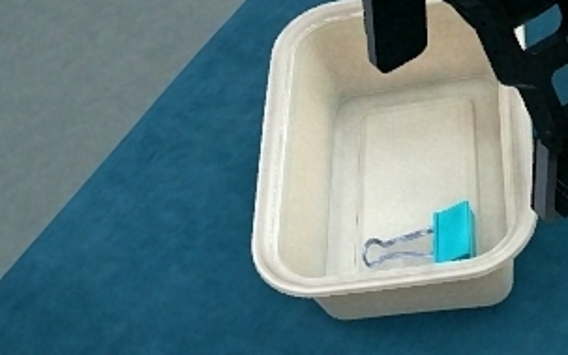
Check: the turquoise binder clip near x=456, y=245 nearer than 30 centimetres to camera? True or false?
False
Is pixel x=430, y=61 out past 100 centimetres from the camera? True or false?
False
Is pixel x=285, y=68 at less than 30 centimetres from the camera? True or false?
False
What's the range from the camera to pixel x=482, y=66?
About 69.1 centimetres
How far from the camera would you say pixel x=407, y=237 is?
About 63.3 centimetres
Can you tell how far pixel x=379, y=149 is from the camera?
About 68.1 centimetres
